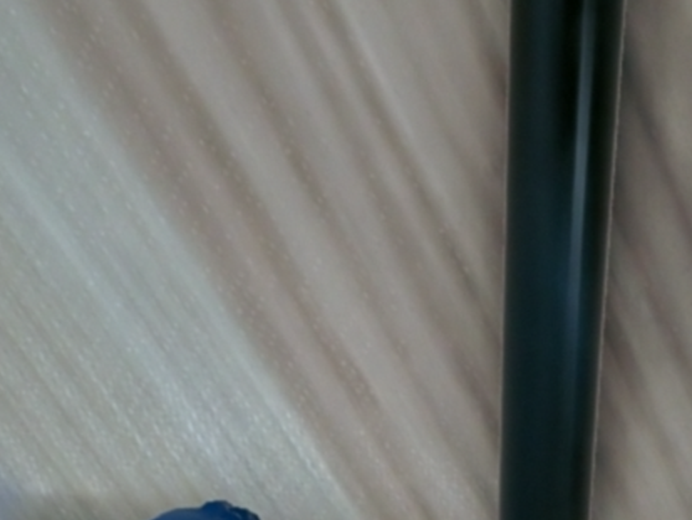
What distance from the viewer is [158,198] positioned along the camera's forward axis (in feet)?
0.533

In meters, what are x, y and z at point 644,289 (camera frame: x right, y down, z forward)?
(0.034, 0.003, 0.164)

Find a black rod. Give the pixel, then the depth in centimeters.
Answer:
[557, 104], 13.9 centimeters

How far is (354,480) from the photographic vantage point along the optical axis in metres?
0.183

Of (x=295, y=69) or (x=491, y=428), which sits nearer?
(x=295, y=69)

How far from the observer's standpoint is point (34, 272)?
16.9cm

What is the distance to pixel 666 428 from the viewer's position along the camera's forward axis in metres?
0.175

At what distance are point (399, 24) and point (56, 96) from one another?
3.8cm

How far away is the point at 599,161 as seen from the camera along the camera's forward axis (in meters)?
0.144

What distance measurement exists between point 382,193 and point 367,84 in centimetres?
1.3

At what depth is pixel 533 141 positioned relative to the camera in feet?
0.467

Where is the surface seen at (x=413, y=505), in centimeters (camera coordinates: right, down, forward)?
(0.9, 3.1, 18.4)

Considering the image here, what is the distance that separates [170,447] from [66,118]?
0.151 feet

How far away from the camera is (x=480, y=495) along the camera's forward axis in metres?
0.183

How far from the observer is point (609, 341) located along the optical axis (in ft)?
0.552
